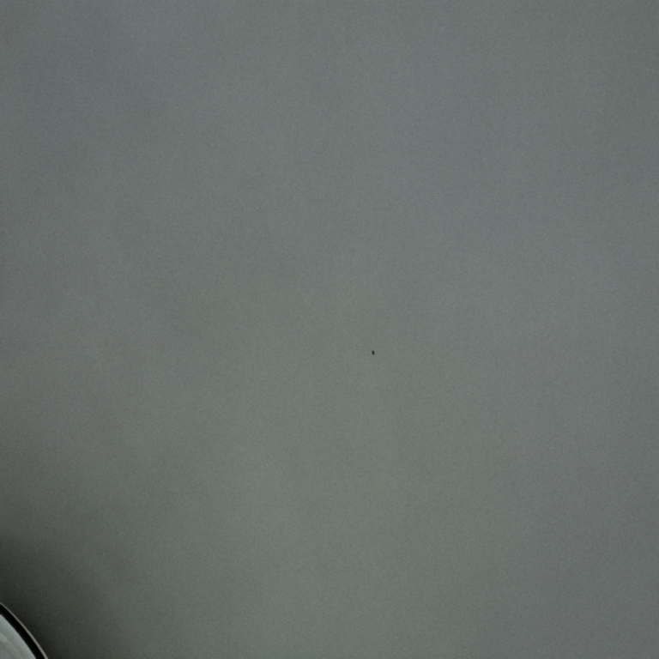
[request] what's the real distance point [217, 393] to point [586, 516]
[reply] 15.7 cm.
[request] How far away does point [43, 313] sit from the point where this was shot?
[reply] 33.9 cm.
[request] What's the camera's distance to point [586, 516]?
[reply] 27.9 cm.
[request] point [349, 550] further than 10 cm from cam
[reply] Yes.
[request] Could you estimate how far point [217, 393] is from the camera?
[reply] 31.7 cm.
